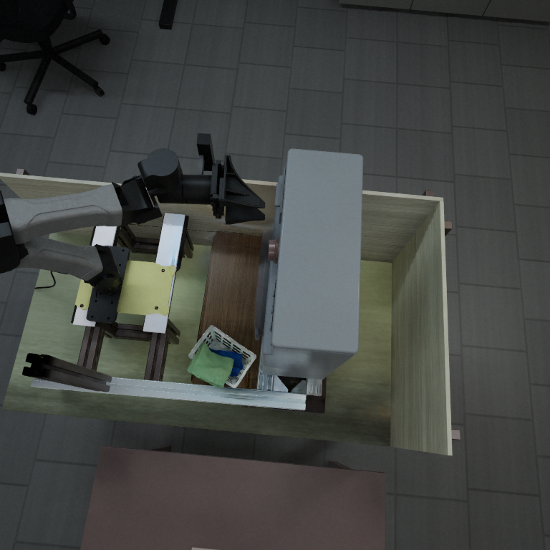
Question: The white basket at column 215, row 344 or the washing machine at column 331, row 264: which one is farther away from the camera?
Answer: Between the white basket at column 215, row 344 and the washing machine at column 331, row 264, the one lying at greater depth is the white basket.

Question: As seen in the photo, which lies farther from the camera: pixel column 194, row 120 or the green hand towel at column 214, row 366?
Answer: Comparing how far pixel column 194, row 120 and the green hand towel at column 214, row 366 are from the camera, the farther is pixel column 194, row 120.

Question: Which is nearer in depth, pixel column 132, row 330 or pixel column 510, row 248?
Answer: Depth-wise, of pixel column 132, row 330 and pixel column 510, row 248, the nearer is pixel column 132, row 330.

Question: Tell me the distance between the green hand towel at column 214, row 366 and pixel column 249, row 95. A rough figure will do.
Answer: The estimated distance from pixel column 249, row 95 to the green hand towel at column 214, row 366 is 1.9 m.

